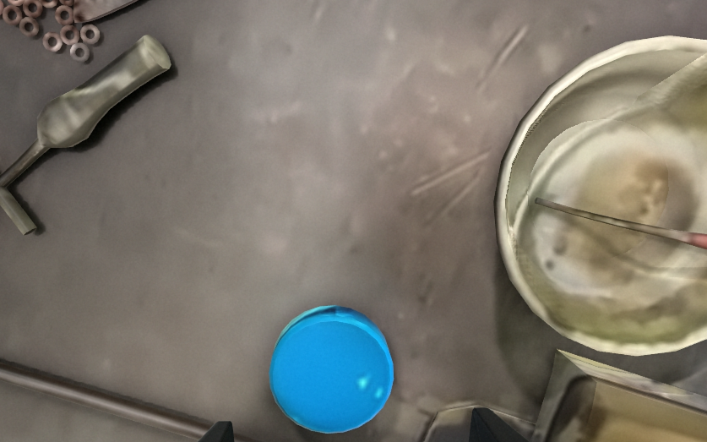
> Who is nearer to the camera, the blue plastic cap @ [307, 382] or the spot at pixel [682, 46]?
spot at pixel [682, 46]
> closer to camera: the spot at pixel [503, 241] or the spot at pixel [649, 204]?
spot at pixel [503, 241]
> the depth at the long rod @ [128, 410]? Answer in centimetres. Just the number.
13.9
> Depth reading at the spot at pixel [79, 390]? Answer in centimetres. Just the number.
13.9
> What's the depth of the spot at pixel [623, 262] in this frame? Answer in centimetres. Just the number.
14.0
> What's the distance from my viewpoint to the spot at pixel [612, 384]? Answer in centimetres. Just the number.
12.8
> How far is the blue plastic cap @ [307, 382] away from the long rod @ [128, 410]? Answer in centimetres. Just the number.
4.9
